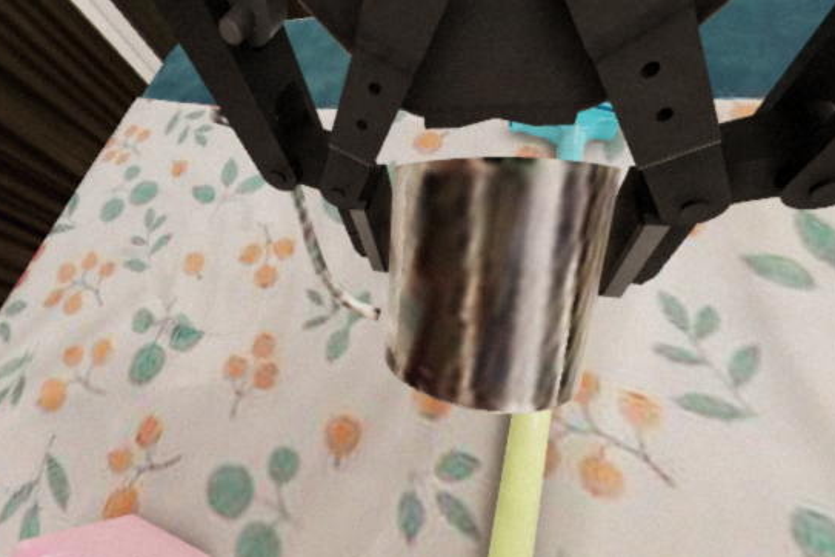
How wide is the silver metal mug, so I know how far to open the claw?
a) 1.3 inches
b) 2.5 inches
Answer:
b
